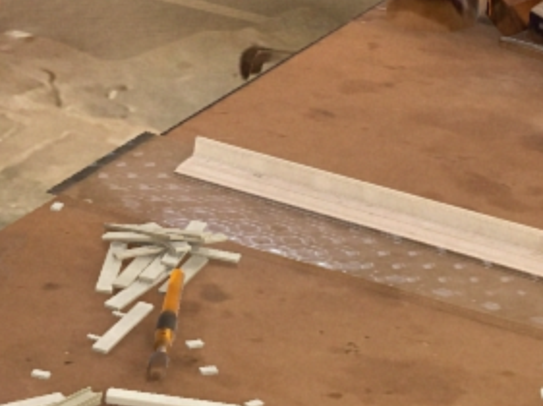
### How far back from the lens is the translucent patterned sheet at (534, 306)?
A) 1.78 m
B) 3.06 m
A

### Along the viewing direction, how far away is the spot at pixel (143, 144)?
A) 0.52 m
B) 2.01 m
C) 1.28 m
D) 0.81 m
B

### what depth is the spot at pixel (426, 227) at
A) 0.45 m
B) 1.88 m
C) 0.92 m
B

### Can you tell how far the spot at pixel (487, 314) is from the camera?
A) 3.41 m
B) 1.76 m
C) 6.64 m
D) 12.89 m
B

